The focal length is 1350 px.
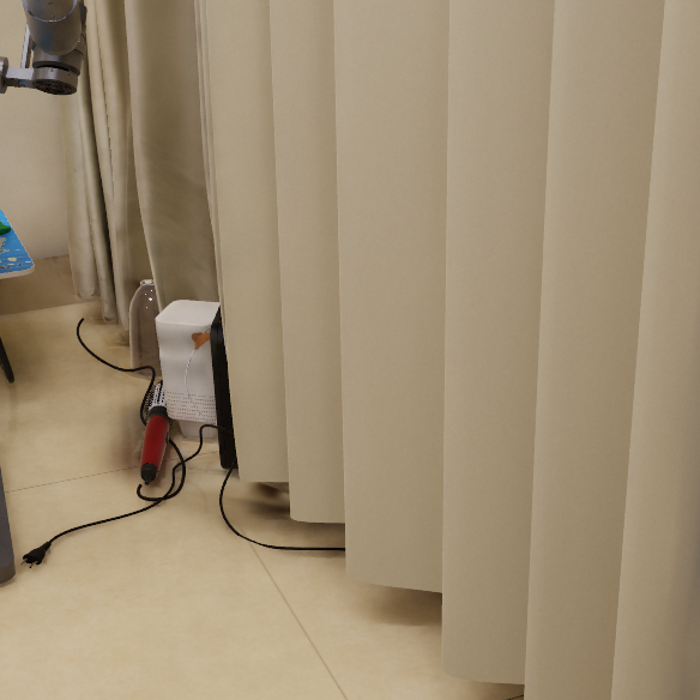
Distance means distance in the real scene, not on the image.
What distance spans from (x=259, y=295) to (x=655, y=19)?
893mm

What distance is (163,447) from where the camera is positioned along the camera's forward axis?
90.47 inches

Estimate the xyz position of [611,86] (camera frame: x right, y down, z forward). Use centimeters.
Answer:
(23.3, -23.4, 119.6)

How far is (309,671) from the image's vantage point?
1773 millimetres

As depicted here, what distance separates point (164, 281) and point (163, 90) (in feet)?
1.12

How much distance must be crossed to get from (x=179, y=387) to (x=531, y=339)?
103.0 cm

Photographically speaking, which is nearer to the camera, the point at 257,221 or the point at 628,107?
the point at 628,107

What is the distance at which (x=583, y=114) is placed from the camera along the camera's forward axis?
120.8 centimetres

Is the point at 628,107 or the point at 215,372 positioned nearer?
the point at 628,107

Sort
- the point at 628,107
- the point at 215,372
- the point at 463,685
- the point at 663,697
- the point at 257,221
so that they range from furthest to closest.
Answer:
the point at 215,372 > the point at 257,221 > the point at 463,685 > the point at 663,697 > the point at 628,107

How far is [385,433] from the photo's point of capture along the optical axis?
5.668ft

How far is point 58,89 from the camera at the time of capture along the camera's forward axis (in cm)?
220.7

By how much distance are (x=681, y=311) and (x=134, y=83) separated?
1385mm

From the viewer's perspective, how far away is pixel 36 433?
242.3 centimetres

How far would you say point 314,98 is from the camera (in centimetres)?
172.3

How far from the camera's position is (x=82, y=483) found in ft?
7.38

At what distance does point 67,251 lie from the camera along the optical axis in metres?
2.95

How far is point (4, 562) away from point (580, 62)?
1.20m

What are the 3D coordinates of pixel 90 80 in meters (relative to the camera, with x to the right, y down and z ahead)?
(-0.488, -0.506, 2.536)

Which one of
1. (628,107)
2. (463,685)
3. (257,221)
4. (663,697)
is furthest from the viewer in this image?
(257,221)

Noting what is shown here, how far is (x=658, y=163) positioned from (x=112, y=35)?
153.9 centimetres

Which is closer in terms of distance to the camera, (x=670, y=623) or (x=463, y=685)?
(x=670, y=623)

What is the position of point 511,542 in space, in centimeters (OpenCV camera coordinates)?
(18.5, 22.1, 154.4)
